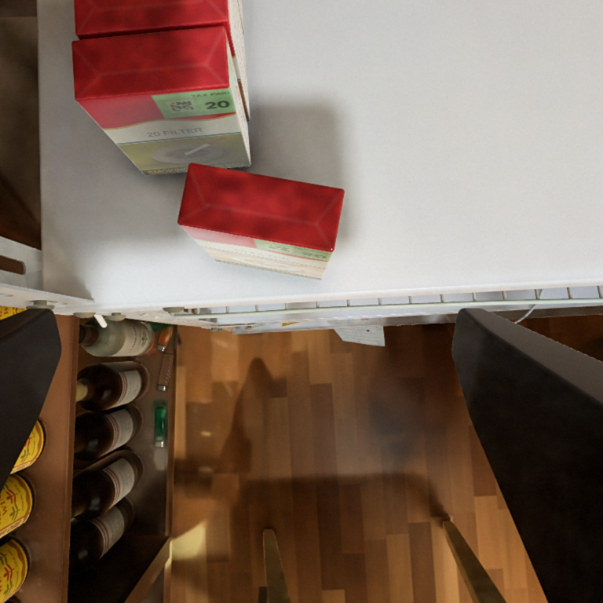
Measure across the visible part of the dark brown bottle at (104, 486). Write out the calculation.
True size ≈ 8.1 cm
Edges: (92, 464), (114, 504)
Apparent size = sqrt((114 - 92)^2 + (504 - 464)^2) = 46 px
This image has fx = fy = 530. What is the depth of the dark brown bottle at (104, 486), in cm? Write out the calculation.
Distance = focal length * true size / apparent size = 530 * 8.1 / 46 = 93.3 cm
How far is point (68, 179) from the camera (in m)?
0.277
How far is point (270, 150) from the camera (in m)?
0.275
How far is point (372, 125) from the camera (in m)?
0.274
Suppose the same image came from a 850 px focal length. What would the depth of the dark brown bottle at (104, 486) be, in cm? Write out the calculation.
Distance = focal length * true size / apparent size = 850 * 8.1 / 46 = 149.7 cm
